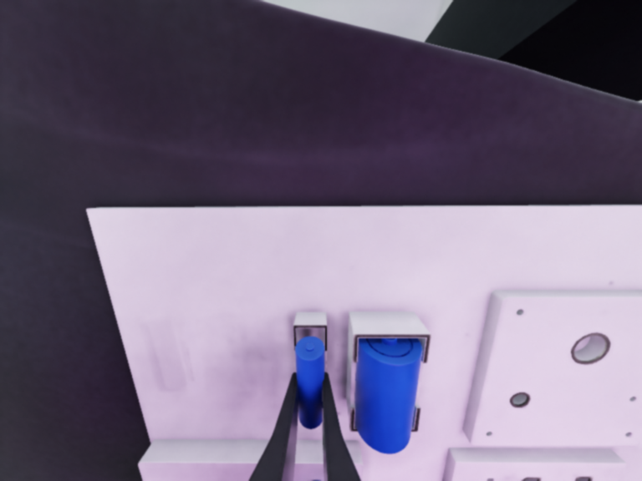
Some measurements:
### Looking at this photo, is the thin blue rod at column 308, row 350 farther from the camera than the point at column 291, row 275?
No.

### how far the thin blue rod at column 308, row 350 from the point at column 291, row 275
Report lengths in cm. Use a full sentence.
Taking depth into account, the thin blue rod at column 308, row 350 and the point at column 291, row 275 are 4.0 centimeters apart.

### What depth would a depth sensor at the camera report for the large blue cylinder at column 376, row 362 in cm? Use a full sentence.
In camera coordinates, the large blue cylinder at column 376, row 362 has a depth of 9.8 centimeters.

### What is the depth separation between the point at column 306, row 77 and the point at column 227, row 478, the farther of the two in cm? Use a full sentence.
In this image, the point at column 227, row 478 is behind the point at column 306, row 77 by roughly 3.8 centimeters.

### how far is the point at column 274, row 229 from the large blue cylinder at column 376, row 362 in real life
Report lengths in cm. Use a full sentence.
Measured in 3D, the distance from the large blue cylinder at column 376, row 362 to the point at column 274, row 229 is 8.3 centimeters.

